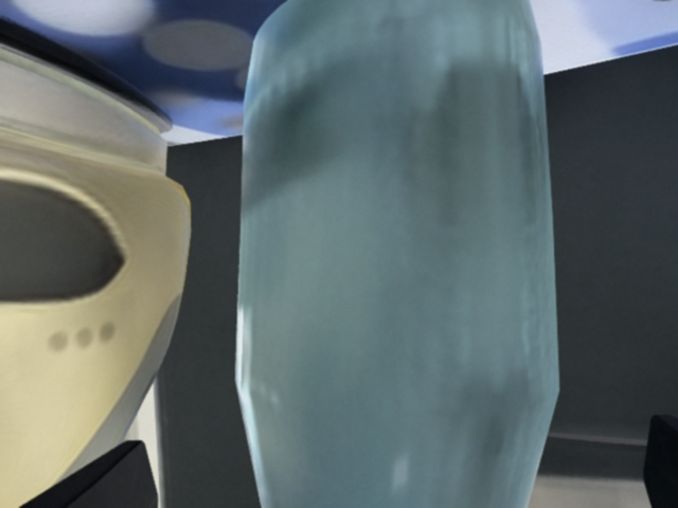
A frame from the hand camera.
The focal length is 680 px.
Operator: Teleop check — nudging the hand 0.1 meters forward, would it still be short of the spot at pixel (97, 321)?
a. No
b. Yes
Robot: a
Operator: The spot at pixel (97, 321) is on the left or the right of the end effector?
a. right
b. left
Robot: b
Operator: In this wrist-cam shot, is the spot at pixel (488, 165) on the left or the right side of the fingers?
a. right
b. left
Robot: a
Operator: left or right to line up w/ the spot at pixel (328, 182)?
a. left
b. right
Robot: a
Operator: Looking at this photo, what's the depth of the spot at pixel (328, 182)?
a. 0.11 meters
b. 0.06 meters
Robot: a
Operator: I want to know how far the spot at pixel (488, 165) is from the camera.
a. 0.10 meters
b. 0.03 meters
c. 0.06 meters
d. 0.18 meters
Robot: a
